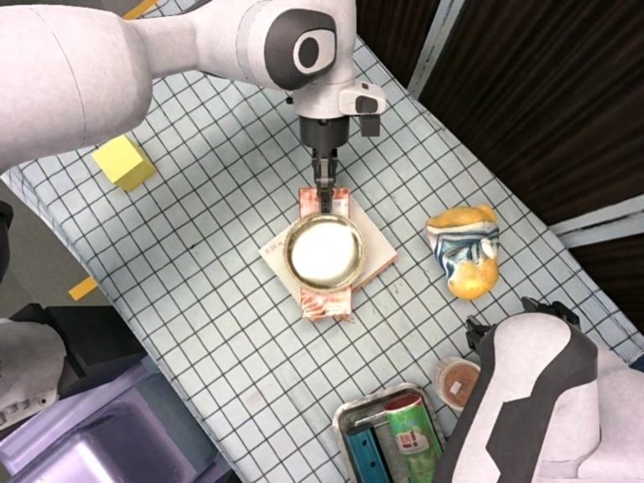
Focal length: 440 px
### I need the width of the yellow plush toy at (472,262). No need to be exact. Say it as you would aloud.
Eleven centimetres.

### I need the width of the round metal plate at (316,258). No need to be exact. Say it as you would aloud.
Fourteen centimetres.

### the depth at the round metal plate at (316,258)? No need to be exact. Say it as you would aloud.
Seventy-four centimetres.

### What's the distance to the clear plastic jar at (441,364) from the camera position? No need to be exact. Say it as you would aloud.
Seventy-eight centimetres.

